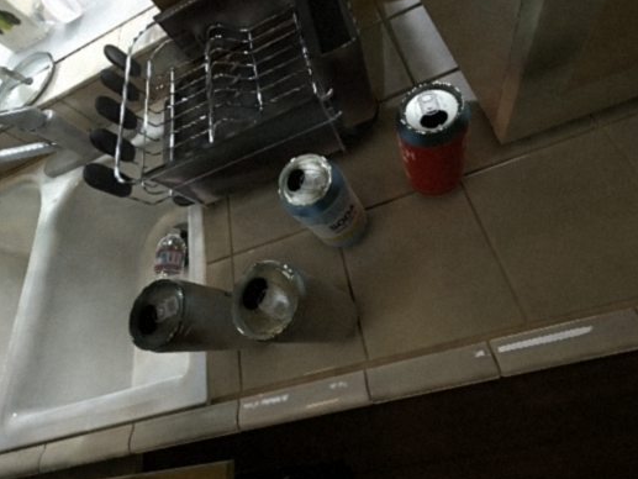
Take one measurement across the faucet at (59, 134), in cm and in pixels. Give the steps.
True size ≈ 12.0 cm
Opposite edges: (47, 110), (76, 167)
Apparent size = √((76 − 47)² + (167 − 110)²) = 64 px
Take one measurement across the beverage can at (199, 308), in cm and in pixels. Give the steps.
True size ≈ 5.8 cm
Opposite edges: (199, 283), (199, 351)
Apparent size = 351 − 283 = 68 px
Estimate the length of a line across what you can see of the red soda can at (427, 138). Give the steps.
True size ≈ 6.2 cm
Opposite edges: (398, 138), (467, 138)
Apparent size = 467 − 398 = 69 px
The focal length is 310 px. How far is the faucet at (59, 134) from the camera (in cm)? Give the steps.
Distance = focal length × true size ÷ apparent size = 310 × 12.0 ÷ 64 = 58.1 cm
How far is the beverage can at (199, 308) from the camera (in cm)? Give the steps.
Distance = focal length × true size ÷ apparent size = 310 × 5.8 ÷ 68 = 26.4 cm
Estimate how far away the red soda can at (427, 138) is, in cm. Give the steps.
Distance = focal length × true size ÷ apparent size = 310 × 6.2 ÷ 69 = 27.9 cm
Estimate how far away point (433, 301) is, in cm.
32.4
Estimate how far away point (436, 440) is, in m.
1.016
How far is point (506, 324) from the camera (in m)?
0.296
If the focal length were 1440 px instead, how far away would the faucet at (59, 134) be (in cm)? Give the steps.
Distance = focal length × true size ÷ apparent size = 1440 × 12.0 ÷ 64 = 270.0 cm
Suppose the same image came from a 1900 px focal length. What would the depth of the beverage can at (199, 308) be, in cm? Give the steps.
Distance = focal length × true size ÷ apparent size = 1900 × 5.8 ÷ 68 = 162.1 cm
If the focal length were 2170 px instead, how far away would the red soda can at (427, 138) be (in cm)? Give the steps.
Distance = focal length × true size ÷ apparent size = 2170 × 6.2 ÷ 69 = 195.0 cm
